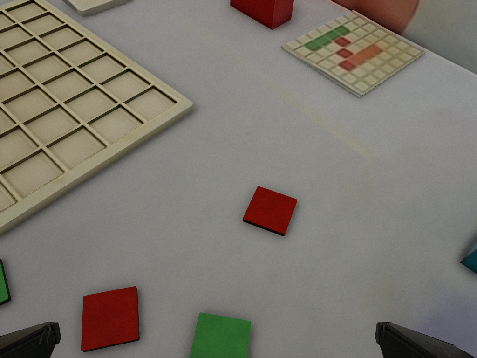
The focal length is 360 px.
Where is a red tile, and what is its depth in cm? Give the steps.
Pixel: (117, 320)
Edge pixels: (82, 324), (138, 313)
Size in pixels = √((138 - 82)² + (324 - 313)²) = 57 px
Actual size ≈ 2.5 cm
Depth = focal length × actual size / size in pixels = 360 × 2.5 / 57 = 15.8 cm
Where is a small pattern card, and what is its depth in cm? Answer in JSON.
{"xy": [351, 50], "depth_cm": 30.1}
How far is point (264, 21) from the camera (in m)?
0.320
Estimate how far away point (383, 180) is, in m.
0.221
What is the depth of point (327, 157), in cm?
23.1
